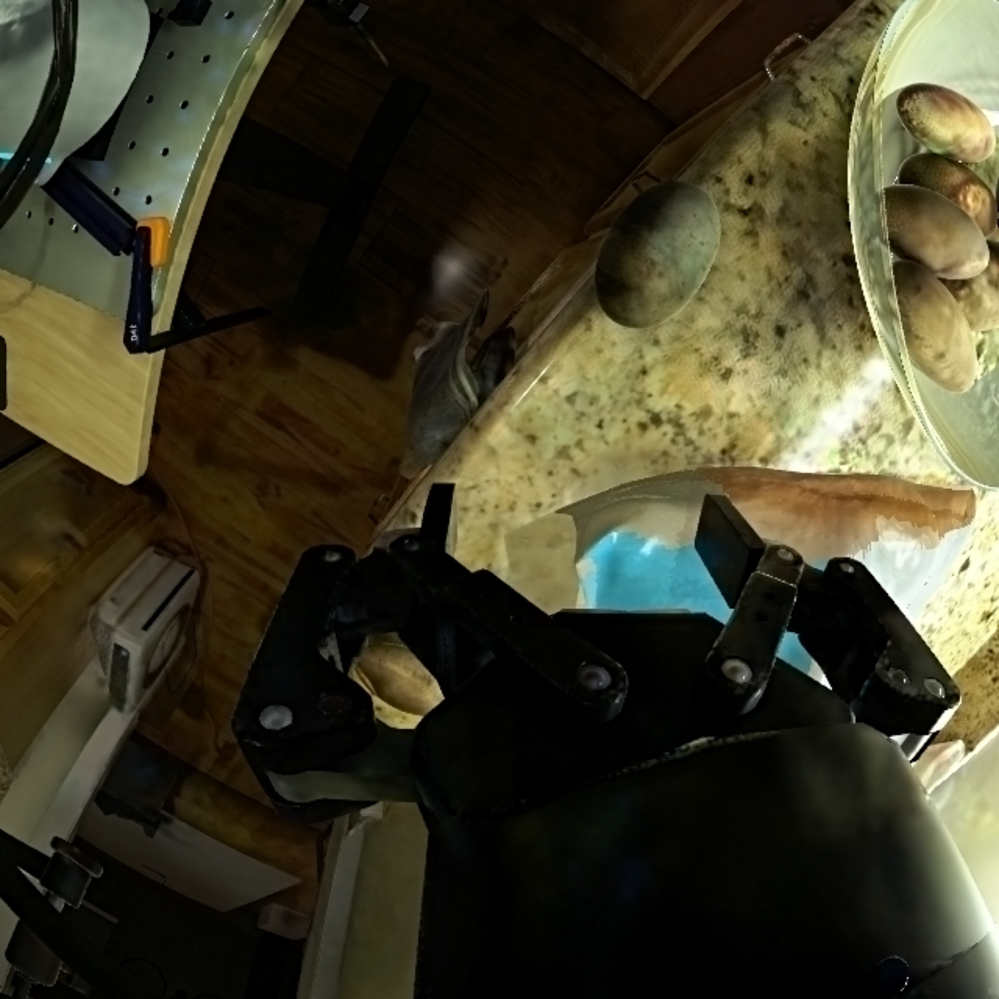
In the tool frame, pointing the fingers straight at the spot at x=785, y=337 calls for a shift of 5.6 inches right and 2.2 inches up.
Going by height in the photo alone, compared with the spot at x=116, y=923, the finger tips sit higher.
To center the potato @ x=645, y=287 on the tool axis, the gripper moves 1.5 inches right and 2.9 inches up.
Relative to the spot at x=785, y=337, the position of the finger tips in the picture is lower.
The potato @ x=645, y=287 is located 4.2 inches from the end effector's fingertips.
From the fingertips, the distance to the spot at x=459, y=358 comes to 9.8 inches.
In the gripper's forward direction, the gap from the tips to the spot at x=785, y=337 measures 4.4 inches.
